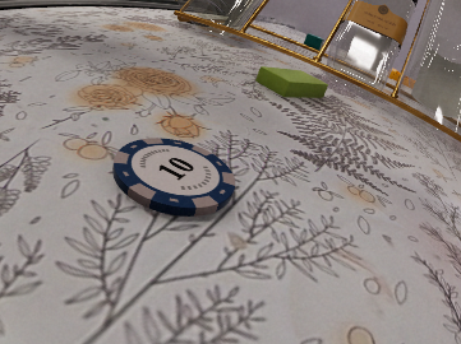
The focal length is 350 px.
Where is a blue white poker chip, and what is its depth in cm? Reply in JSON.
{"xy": [192, 175], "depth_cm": 10.8}
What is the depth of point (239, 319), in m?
0.073
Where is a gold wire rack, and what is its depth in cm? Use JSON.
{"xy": [346, 77], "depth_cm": 31.2}
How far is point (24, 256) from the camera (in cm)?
6.9
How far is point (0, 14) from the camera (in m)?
0.253
